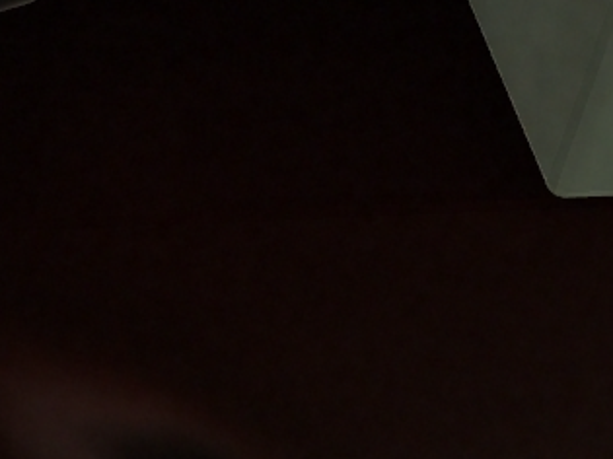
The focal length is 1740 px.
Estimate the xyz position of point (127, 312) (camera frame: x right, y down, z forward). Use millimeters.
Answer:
(-34, 16, 330)

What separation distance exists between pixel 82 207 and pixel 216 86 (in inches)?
1.69

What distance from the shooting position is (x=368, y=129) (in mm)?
337

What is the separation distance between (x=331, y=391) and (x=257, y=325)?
0.100 ft

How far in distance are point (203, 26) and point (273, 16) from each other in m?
0.015

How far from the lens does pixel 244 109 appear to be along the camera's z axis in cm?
33.5

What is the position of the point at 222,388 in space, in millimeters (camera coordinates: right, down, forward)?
(-17, 32, 354)

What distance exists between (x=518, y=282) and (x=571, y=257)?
0.012 metres

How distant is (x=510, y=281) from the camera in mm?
349

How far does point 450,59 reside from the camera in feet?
1.167

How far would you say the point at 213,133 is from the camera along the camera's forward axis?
329 millimetres

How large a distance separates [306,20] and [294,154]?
1.59 inches

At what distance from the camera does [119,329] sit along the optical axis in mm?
333

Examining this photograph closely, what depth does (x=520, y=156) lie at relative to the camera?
33.9cm

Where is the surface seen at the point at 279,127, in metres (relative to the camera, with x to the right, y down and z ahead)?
(-0.005, -0.019, 0.333)

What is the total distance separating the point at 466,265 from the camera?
34.1 cm

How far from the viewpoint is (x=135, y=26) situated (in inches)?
13.63
